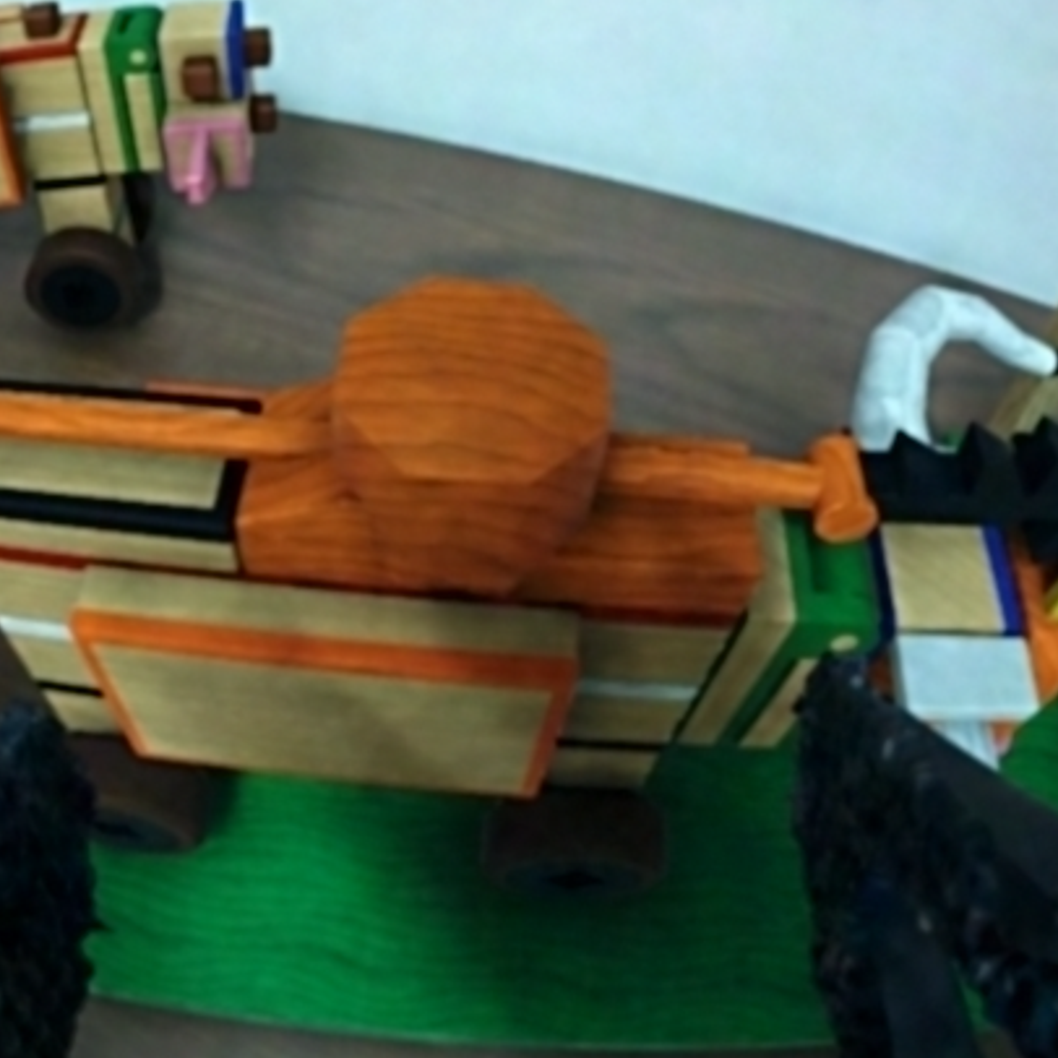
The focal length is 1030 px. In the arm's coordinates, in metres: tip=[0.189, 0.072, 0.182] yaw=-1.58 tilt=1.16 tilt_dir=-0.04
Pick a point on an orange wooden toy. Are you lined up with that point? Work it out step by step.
Orange wooden toy: at (402, 493)
Where the gripper would land if it went straight down: (411, 1020)
Error right in the image: about -0.004 m
Error up in the image: about 0.056 m
Image right, in the arm's axes = (cos(yaw), sin(yaw)) = (cos(-1.58), sin(-1.58)) = (-0.009, -1.000)
Image up, in the arm's axes = (-sin(yaw), cos(yaw)) = (1.000, -0.009)
Move = error right * image right + error up * image up = -0.004 * (-0.009, -1.000) + 0.056 * (1.000, -0.009) = (0.056, 0.003) m
Goal = tip + move = (0.189, 0.072) + (0.056, 0.003) = (0.245, 0.075) m
Distance to move = sqrt(0.056^2 + 0.003^2) = 0.056 m
Lined up (within 0.02 m)? 0.056 >= 0.02, so no
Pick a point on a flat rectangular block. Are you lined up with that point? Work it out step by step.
Flat rectangular block: at (267, 694)
Where the gripper would land if it went straight down: (411, 1020)
Error right in the image: about -0.029 m
Error up in the image: about 0.049 m
Image right, in the arm's axes = (cos(yaw), sin(yaw)) = (cos(-1.58), sin(-1.58)) = (-0.009, -1.000)
Image up, in the arm's axes = (-sin(yaw), cos(yaw)) = (1.000, -0.009)
Move = error right * image right + error up * image up = -0.029 * (-0.009, -1.000) + 0.049 * (1.000, -0.009) = (0.049, 0.029) m
Goal = tip + move = (0.189, 0.072) + (0.049, 0.029) = (0.238, 0.101) m
Distance to move = sqrt(0.049^2 + 0.029^2) = 0.057 m
Lined up (within 0.02 m)? 0.057 >= 0.02, so no
